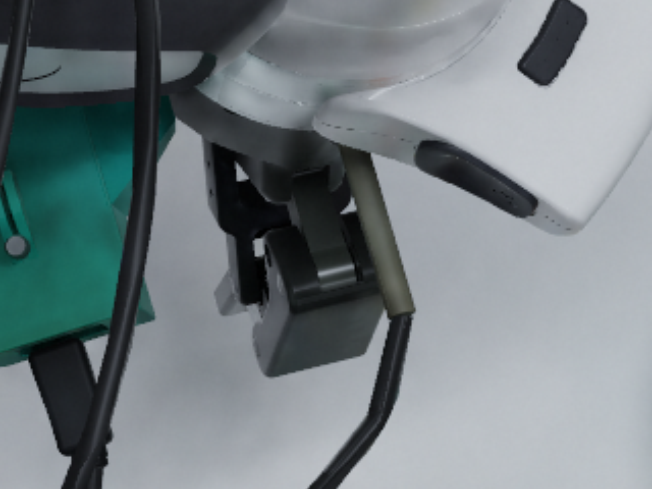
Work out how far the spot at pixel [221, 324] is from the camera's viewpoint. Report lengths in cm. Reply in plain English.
In this image, the depth of the spot at pixel [221, 324] is roughly 157 cm.

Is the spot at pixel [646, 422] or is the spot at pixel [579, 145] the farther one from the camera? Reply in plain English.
Of the two, the spot at pixel [646, 422] and the spot at pixel [579, 145], the farther is the spot at pixel [646, 422].

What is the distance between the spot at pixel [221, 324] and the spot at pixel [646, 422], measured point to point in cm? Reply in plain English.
The vector from the spot at pixel [221, 324] to the spot at pixel [646, 422] has a length of 13 cm.

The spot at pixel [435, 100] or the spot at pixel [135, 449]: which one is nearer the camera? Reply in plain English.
Between the spot at pixel [135, 449] and the spot at pixel [435, 100], the nearer to the camera turns out to be the spot at pixel [435, 100].

